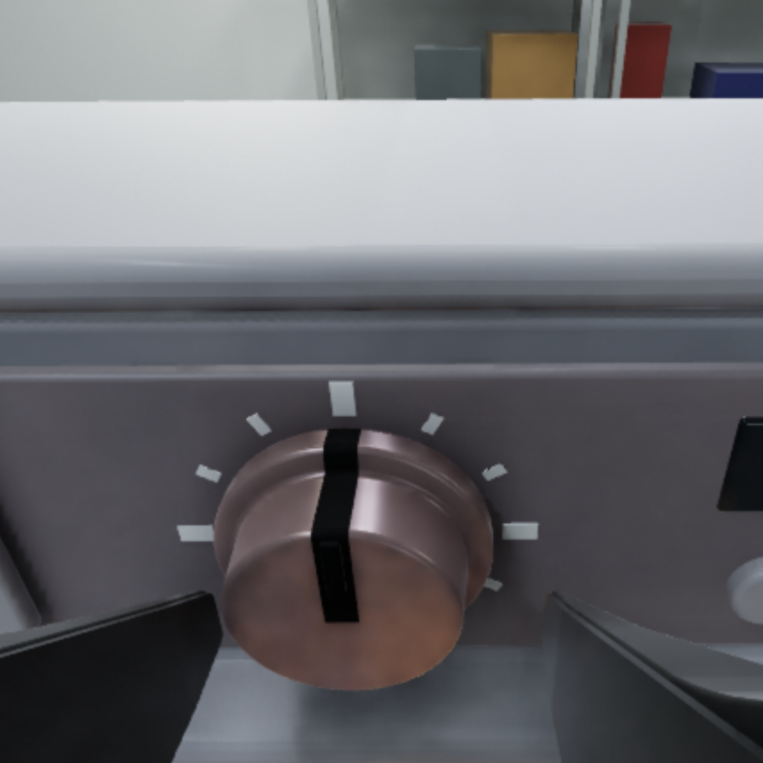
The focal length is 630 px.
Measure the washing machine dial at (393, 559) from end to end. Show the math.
Real span ≈ 4.9 cm
Endpoints: (216, 559), (492, 559)
Span in the image = 492 − 216 = 276 px
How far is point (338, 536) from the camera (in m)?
0.090
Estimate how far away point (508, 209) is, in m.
0.108
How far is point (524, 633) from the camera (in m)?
0.131
